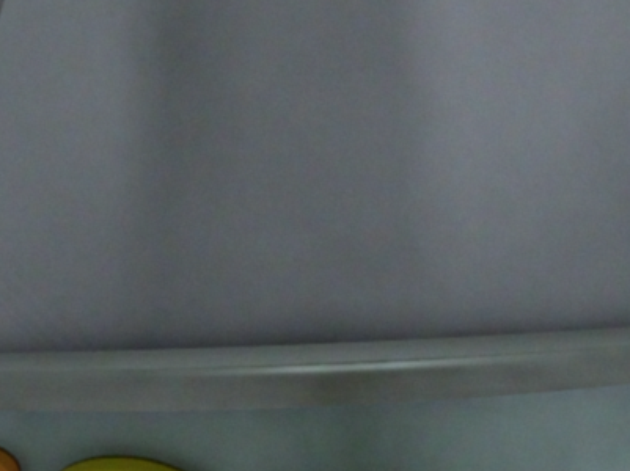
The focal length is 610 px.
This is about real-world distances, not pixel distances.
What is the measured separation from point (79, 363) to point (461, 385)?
0.06 m

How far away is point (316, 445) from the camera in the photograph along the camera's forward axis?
3.91 inches

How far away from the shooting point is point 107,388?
3.68 inches

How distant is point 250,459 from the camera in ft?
0.33

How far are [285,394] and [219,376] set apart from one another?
0.036 ft

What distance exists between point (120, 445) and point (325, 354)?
4.1 cm

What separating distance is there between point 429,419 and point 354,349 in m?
0.02

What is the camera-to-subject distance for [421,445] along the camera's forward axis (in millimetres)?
100

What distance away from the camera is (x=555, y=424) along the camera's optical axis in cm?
9.9

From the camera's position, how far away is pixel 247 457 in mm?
100

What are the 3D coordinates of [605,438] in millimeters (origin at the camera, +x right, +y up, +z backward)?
(55, -37, -100)

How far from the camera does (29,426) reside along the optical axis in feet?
0.32

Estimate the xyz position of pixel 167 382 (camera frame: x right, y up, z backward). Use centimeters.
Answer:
(-2.4, -2.3, -9.3)

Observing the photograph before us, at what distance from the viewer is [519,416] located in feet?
0.32

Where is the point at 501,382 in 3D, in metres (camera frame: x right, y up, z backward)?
(0.031, -0.024, -0.094)

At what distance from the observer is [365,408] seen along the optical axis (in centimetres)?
9.7
